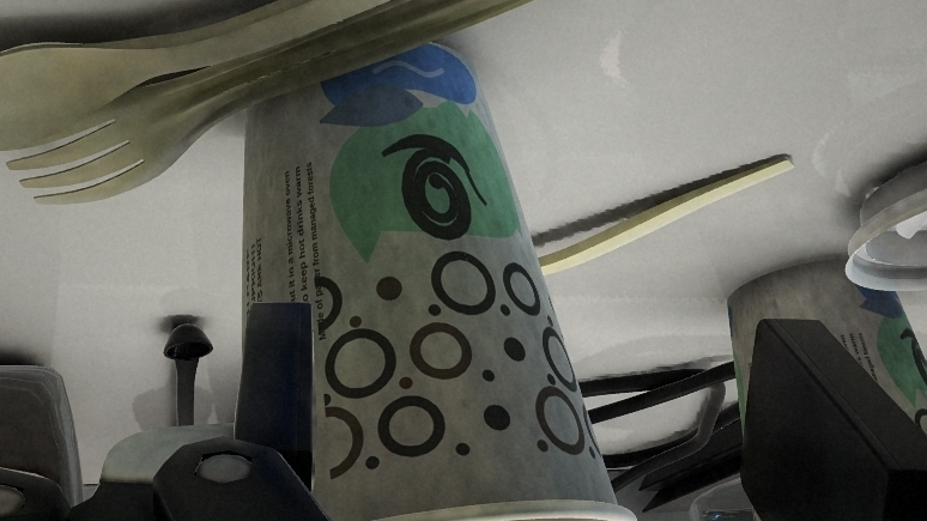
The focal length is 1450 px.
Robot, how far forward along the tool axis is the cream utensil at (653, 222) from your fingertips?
26 cm.
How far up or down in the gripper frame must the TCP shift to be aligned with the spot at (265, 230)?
Down by 4 cm.
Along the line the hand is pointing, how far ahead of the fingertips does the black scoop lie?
31 cm.
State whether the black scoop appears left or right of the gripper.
Left.
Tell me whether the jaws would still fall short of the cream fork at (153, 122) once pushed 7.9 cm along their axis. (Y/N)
Y.
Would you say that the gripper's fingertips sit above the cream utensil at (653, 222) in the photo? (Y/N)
N.
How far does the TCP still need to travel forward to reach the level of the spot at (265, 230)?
15 cm.
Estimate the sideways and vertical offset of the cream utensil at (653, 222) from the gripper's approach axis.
Right by 8 cm, down by 7 cm.
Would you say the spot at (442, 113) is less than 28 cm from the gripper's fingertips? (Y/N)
Y.
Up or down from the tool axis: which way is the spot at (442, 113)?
Down.
